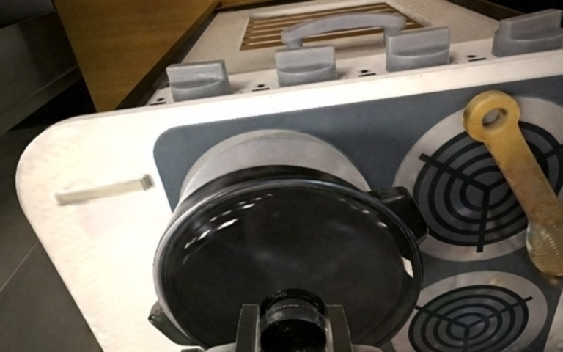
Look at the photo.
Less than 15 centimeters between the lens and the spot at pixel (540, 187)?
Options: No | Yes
No
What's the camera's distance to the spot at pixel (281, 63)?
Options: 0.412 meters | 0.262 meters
0.262 meters
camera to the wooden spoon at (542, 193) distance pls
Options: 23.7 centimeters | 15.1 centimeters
23.7 centimeters
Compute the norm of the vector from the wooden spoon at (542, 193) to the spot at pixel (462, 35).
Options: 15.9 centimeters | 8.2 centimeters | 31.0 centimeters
15.9 centimeters
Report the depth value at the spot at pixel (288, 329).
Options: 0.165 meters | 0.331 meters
0.165 meters
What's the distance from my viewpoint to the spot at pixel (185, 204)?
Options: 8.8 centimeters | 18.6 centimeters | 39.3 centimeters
18.6 centimeters
